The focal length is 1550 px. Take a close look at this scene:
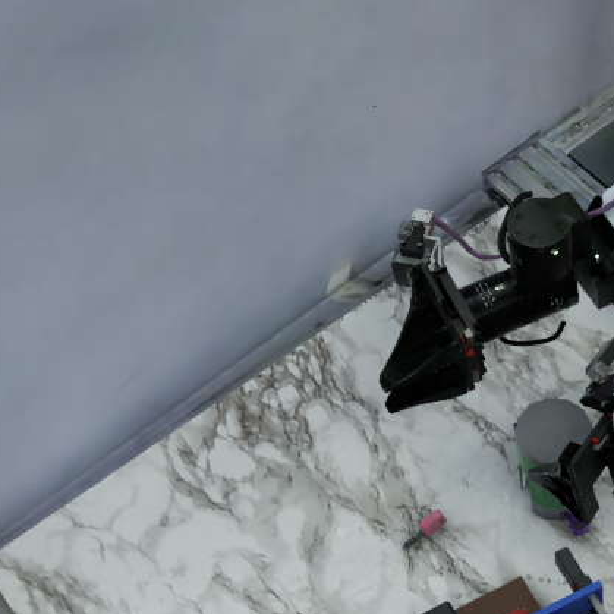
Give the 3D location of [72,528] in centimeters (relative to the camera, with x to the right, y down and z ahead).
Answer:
(-24.5, 23.1, 162.4)

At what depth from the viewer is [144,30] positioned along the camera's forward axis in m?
1.321

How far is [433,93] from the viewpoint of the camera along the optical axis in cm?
163.3

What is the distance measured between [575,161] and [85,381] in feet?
2.123

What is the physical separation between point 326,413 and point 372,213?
22.9 centimetres

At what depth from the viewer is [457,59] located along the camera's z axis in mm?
1623

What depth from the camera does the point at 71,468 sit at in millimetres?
1654

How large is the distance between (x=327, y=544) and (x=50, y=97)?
1.784ft

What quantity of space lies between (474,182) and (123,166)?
52.4 centimetres

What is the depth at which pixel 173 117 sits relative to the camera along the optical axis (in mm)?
1412

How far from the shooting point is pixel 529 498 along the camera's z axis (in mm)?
1558

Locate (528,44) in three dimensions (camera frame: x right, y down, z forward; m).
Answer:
(0.240, -0.284, 1.686)

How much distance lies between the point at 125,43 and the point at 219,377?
50.2 cm

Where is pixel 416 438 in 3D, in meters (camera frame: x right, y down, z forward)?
(0.115, 0.138, 1.618)

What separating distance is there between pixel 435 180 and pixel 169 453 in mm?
425

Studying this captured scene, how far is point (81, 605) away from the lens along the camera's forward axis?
157.1cm

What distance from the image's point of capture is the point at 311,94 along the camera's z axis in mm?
1511

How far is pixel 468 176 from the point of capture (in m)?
1.777
